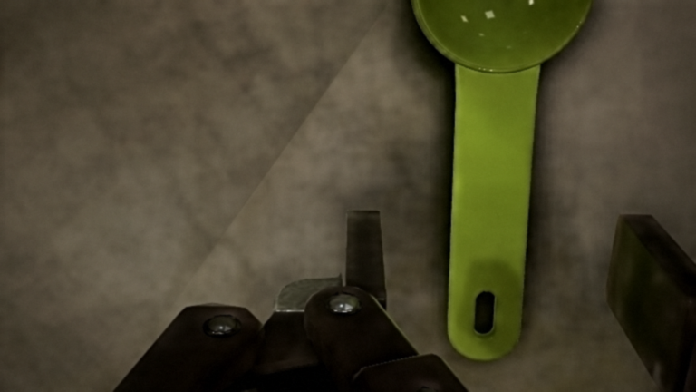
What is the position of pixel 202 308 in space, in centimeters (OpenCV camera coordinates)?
(-2.2, 1.7, 11.9)

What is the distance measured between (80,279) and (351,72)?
9.2 cm

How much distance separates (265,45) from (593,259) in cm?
10.2

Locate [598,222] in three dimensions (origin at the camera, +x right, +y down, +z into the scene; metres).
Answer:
(0.065, 0.007, 0.201)

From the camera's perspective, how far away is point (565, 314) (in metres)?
0.204

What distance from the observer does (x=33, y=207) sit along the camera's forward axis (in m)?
0.206

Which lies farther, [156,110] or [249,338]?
[156,110]

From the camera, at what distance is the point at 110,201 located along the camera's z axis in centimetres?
20.6

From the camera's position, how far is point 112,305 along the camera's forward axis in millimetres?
210

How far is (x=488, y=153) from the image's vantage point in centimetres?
18.8

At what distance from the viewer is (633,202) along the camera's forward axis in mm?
200

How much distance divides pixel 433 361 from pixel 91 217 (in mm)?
135

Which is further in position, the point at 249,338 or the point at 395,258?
the point at 395,258

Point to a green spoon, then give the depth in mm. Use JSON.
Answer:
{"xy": [489, 113], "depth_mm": 185}

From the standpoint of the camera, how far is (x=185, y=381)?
0.334 feet

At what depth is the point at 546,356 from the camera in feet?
0.674

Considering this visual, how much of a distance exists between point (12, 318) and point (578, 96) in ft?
0.533
